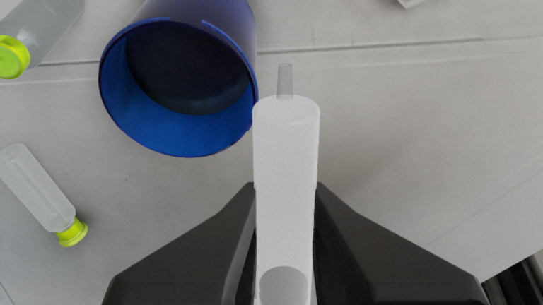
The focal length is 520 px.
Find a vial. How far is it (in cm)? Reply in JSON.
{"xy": [50, 196], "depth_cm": 27.7}
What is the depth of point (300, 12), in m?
0.225
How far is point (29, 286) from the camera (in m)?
0.348
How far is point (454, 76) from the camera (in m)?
0.242
